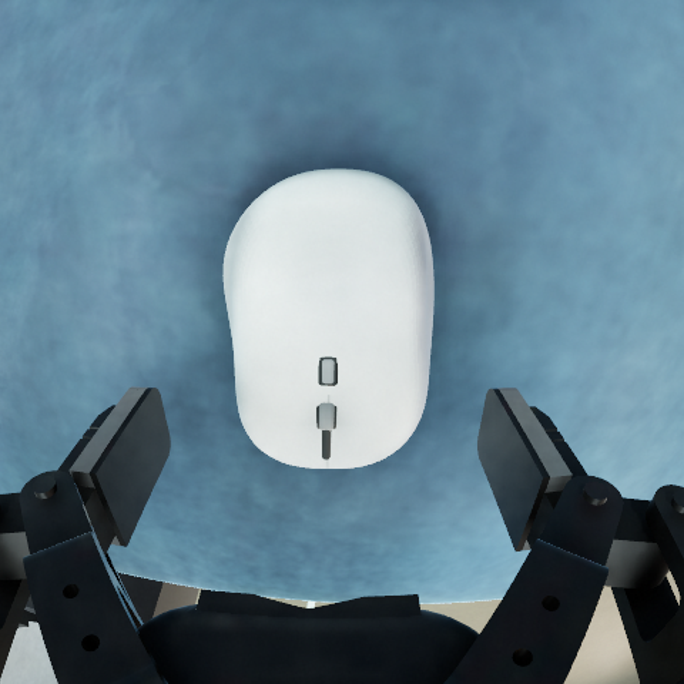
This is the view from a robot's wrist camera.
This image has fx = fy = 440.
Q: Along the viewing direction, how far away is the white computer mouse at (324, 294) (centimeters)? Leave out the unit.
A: 10.1
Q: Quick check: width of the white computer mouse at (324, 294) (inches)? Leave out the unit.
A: 2.1
